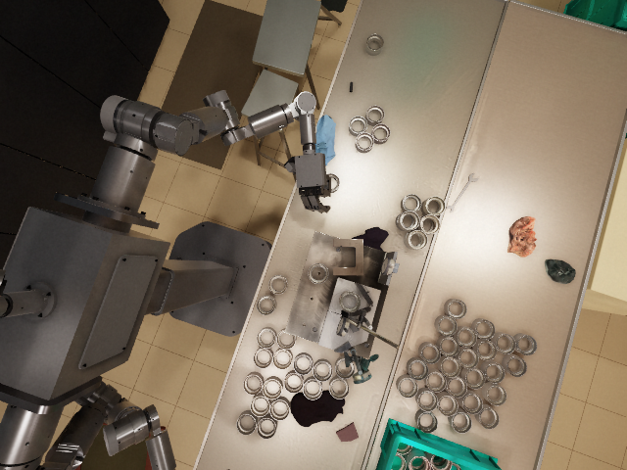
Prompt: In this picture, how far from the camera is pixel x=502, y=467? Roughly is fine. Don't use digits.
Response: One hundred six centimetres

Prompt: In this picture, how far from the camera is the steel fixture base plate @ x=316, y=329? Roughly is fine. Don't use digits.
Response: One hundred four centimetres

Prompt: In this picture, how far from the camera is the grey flat-topped furniture @ x=289, y=49? Roughly is fine. Don't use digits.
Response: One hundred fifty-five centimetres

Prompt: In this picture, how far from the camera is the green plastic crate @ x=452, y=452? Roughly is fine. Don't use digits.
Response: Ninety-eight centimetres

Prompt: In this picture, how far from the camera is pixel x=465, y=120? Roughly is fine. Don't use digits.
Response: One hundred nineteen centimetres

Prompt: In this picture, how far from the camera is pixel x=247, y=359? Roughly is fine. Don't use digits.
Response: One hundred twelve centimetres

Prompt: Along the viewing direction, how far away is pixel x=341, y=150? Roughly is fine. Don't use digits.
Response: One hundred nineteen centimetres

